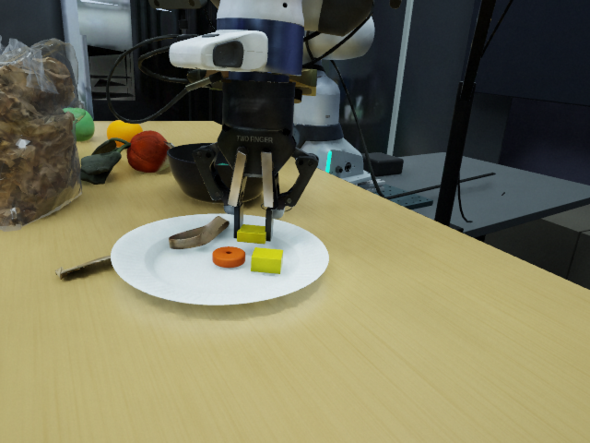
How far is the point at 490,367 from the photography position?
0.360 metres

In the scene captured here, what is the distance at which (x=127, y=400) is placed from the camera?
0.301 m

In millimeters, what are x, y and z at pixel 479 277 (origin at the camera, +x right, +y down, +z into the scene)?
(207, 62, 516)

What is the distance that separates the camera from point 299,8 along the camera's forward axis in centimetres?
44.3

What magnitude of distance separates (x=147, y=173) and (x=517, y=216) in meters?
0.848

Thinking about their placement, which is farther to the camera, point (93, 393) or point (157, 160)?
point (157, 160)

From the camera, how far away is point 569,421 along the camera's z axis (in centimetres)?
31.0

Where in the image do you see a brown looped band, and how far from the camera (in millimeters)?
(199, 233), 545 millimeters

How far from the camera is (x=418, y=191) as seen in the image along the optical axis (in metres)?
1.141

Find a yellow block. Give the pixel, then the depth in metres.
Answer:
(251, 233), 0.510 metres

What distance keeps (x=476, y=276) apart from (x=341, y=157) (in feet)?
1.989

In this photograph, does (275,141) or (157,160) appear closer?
(275,141)

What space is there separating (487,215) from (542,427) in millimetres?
861

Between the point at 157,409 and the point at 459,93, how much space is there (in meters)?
0.790

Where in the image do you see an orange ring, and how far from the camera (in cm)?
(218, 257), 48.7 cm

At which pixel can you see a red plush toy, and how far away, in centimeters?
[155,146], 82.2 centimeters

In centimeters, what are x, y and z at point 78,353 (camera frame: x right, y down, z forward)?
(-16.1, 9.8, 34.2)

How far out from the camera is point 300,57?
0.460m

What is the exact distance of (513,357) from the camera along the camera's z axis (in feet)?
1.229

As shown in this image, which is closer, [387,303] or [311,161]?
[387,303]

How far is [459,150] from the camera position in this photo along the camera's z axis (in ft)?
2.952
